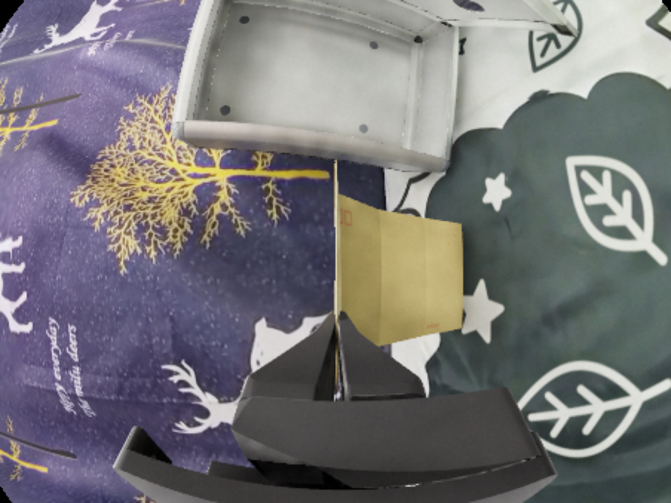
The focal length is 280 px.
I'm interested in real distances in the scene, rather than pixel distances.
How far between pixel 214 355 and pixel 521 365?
12.83 inches

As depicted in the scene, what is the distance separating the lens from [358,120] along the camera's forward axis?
330 millimetres

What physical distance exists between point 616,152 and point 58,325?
611 mm

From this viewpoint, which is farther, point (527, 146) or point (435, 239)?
point (435, 239)

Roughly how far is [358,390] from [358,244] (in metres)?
0.14

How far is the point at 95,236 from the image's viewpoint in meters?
0.27

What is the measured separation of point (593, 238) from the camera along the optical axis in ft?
0.46

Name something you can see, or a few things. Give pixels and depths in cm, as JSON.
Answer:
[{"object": "brown paper envelope", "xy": [410, 278], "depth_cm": 23.4}]

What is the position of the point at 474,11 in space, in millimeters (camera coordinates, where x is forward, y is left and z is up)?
(173, -126, 225)

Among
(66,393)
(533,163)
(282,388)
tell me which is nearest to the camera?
(282,388)

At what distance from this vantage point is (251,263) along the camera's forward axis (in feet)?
1.14

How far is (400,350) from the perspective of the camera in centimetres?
37.7

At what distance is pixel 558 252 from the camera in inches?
6.62

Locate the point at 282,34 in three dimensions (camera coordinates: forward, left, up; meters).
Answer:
(0.270, 0.065, 0.263)

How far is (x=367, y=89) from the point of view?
0.32 metres

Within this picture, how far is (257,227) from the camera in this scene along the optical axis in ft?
1.21

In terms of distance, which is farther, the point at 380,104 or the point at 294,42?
the point at 380,104

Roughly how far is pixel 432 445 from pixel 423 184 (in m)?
0.33
